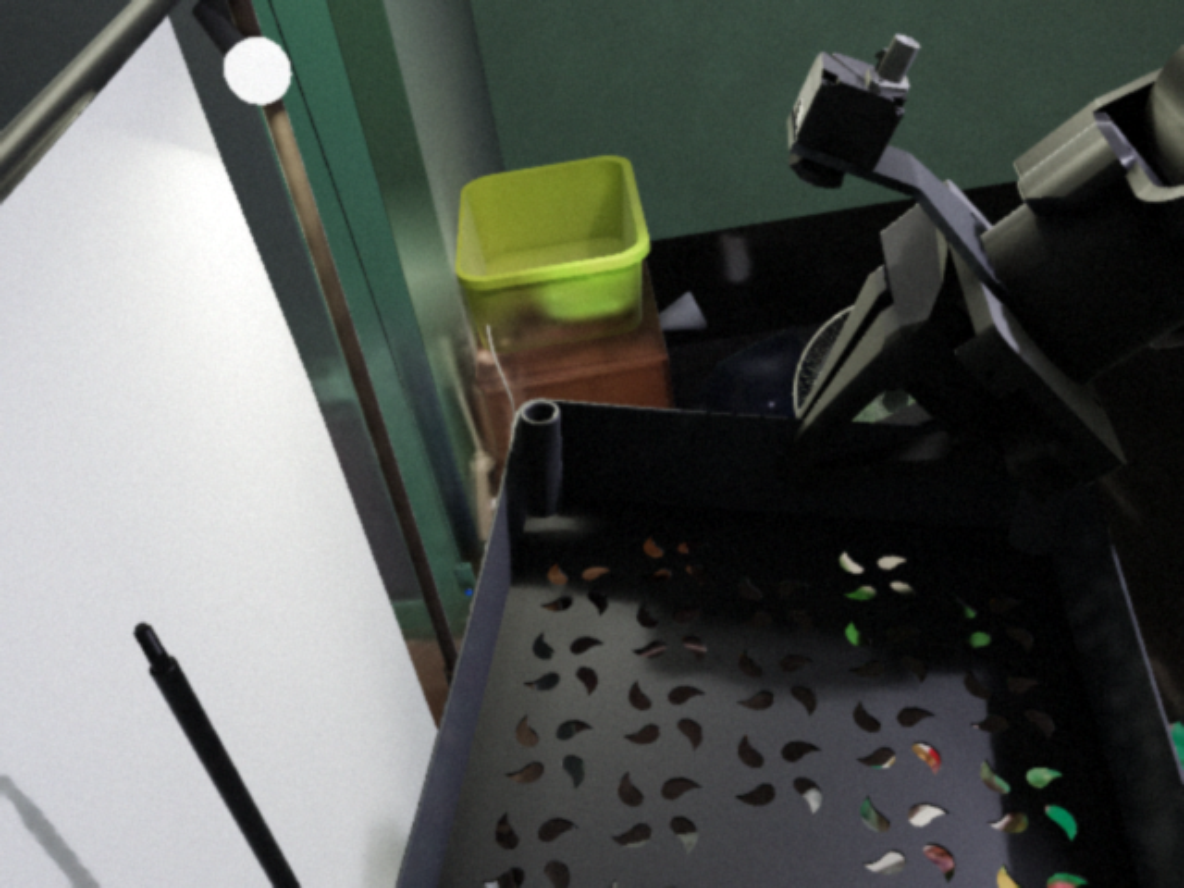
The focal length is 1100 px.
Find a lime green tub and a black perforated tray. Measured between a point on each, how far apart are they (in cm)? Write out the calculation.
Lime green tub: pixel (548, 285), depth ≈ 201.9 cm
Black perforated tray: pixel (1114, 772), depth ≈ 31.7 cm
Difference across the image ≈ 44.7 cm
Depth difference = 201.9 − 31.7 = 170.2 cm
Distance = √(difference across the image² + depth difference²) = √(44.7² + 170.2²) = 176.0 cm
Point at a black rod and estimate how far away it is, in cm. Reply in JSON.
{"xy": [178, 694], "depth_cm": 49.9}
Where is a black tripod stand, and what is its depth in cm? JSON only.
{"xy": [415, 544], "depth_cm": 130.5}
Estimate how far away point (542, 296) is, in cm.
203.6
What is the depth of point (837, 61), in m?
0.312
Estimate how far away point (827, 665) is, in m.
0.354
